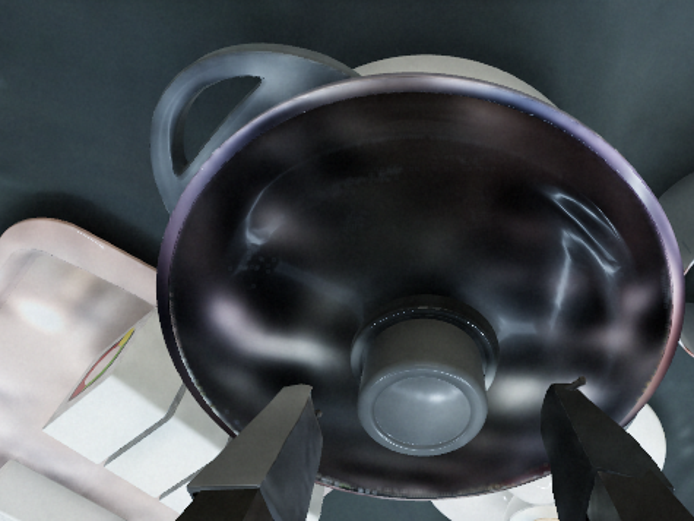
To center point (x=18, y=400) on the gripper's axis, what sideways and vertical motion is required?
6 inches left / 3 inches down

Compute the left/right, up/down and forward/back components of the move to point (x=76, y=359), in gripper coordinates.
5 inches left / 2 inches down / 3 inches forward

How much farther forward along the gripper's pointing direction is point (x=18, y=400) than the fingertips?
3 inches

